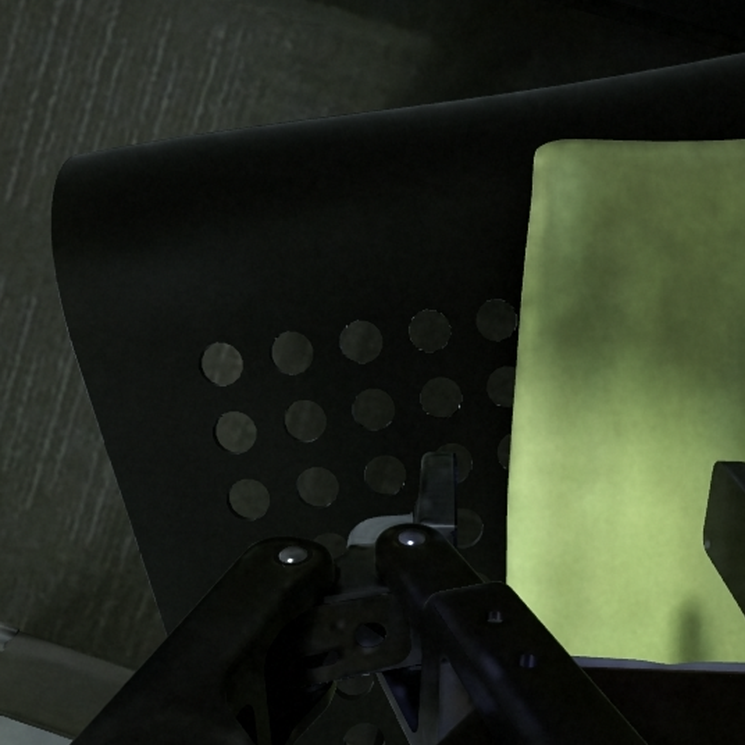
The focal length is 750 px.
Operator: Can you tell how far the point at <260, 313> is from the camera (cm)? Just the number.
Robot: 23.4
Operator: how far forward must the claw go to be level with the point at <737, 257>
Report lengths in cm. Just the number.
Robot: 7.0
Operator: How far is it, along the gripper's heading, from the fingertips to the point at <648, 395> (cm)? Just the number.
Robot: 5.9
